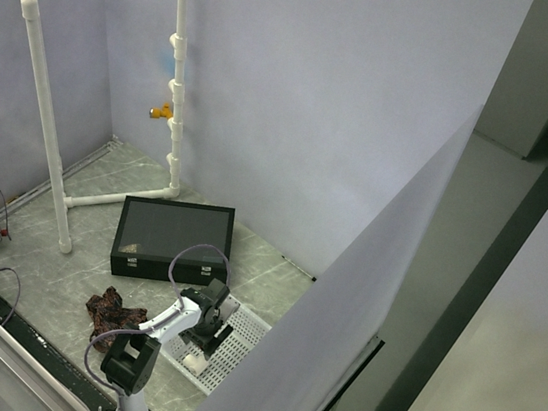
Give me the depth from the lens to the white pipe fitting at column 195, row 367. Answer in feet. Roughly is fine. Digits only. 6
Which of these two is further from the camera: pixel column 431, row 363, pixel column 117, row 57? pixel column 431, row 363
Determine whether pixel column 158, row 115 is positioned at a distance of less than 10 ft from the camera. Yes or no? Yes.
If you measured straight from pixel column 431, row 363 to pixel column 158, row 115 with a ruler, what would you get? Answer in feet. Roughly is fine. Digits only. 5
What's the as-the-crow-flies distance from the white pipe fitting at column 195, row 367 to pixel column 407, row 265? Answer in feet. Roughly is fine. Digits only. 2
